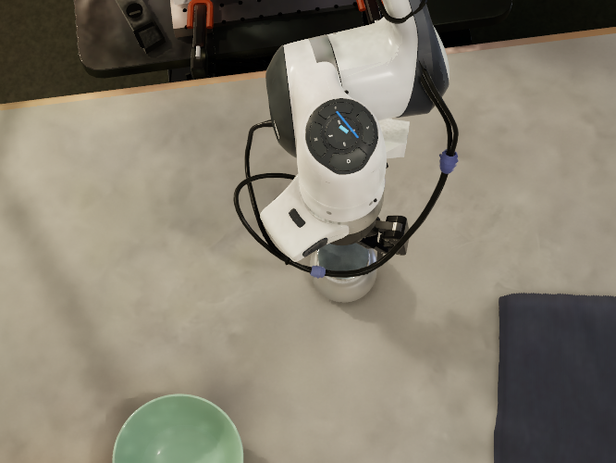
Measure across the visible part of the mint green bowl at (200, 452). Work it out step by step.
Actual size ~ 15.1 cm
Opposite edges: (112, 459), (243, 459)
Apparent size = 243 - 112 = 131 px
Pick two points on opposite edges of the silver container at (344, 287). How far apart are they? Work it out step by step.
Actual size ~ 6.8 cm
Opposite edges: (318, 290), (373, 284)
Apparent size = sqrt((373 - 318)**2 + (290 - 284)**2) = 55 px
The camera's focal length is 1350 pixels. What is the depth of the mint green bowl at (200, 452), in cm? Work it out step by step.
Distance = focal length * actual size / apparent size = 1350 * 15.1 / 131 = 155.6 cm
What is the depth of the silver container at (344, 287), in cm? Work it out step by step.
Distance = focal length * actual size / apparent size = 1350 * 6.8 / 55 = 166.9 cm
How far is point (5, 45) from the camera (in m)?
2.648
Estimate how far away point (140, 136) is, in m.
1.748
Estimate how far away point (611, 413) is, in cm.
159.8
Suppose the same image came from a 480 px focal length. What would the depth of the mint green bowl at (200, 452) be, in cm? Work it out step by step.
Distance = focal length * actual size / apparent size = 480 * 15.1 / 131 = 55.3 cm
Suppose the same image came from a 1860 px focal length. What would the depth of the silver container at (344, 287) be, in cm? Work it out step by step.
Distance = focal length * actual size / apparent size = 1860 * 6.8 / 55 = 230.0 cm
